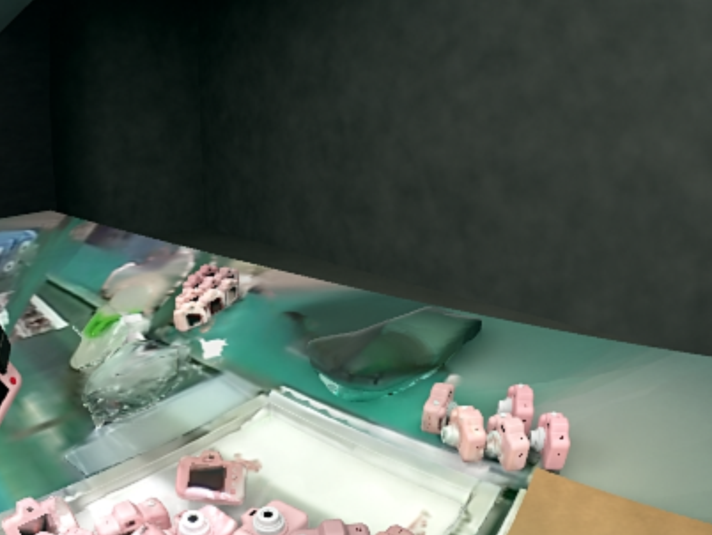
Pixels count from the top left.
shallower of the spot at pixel (192, 310) and the spot at pixel (146, 429): the spot at pixel (146, 429)
depth to the crumpled clear plastic bag near (128, 395): 65.6cm
viewer distance to the spot at pixel (98, 392): 62.6cm
the spot at pixel (436, 390) rearward offset from the spot at pixel (429, 496): 14.6cm
camera-to-spot at pixel (278, 496) distance: 53.0cm
distance from camera to the spot at pixel (328, 429): 64.4cm
